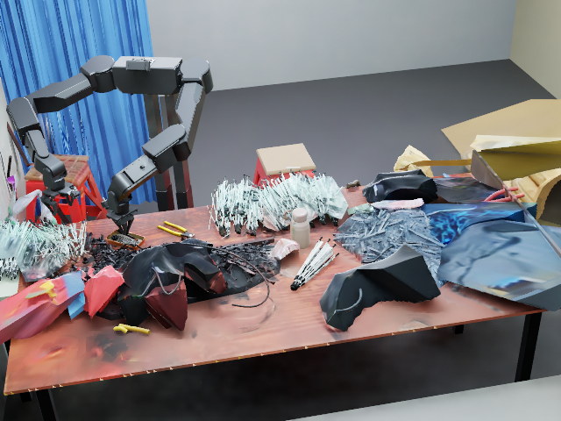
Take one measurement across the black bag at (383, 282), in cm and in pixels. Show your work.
True span ≈ 37.0 cm
Edge pixels: (321, 306), (427, 266)
Span in pixels = √((427 − 321)² + (306 − 266)²) = 113 px
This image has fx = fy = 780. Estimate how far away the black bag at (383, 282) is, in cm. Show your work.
Depth = focal length × true span ÷ span in pixels = 780 × 37.0 ÷ 113 = 255.4 cm
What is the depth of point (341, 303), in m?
2.511
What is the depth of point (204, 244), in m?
2.681
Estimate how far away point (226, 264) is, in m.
2.705
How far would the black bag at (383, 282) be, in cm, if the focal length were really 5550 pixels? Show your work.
Depth = focal length × true span ÷ span in pixels = 5550 × 37.0 ÷ 113 = 1817.3 cm
